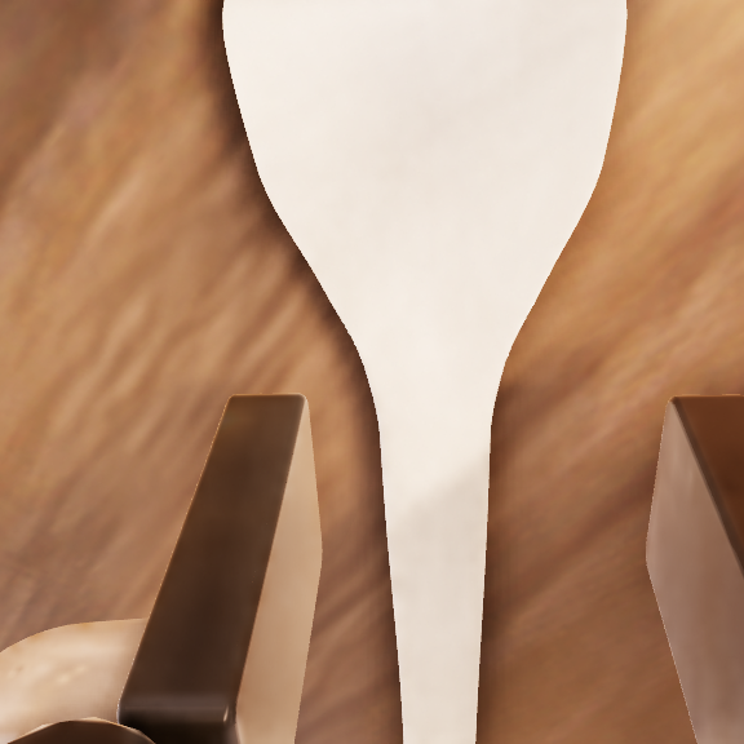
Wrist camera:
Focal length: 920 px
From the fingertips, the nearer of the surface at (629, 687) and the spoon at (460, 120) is the spoon.
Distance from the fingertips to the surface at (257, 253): 3.7cm.
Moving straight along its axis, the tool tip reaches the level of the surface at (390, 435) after 1.3cm.
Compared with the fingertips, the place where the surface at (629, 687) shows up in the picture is lower.
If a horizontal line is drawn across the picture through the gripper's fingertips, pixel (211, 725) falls below it.
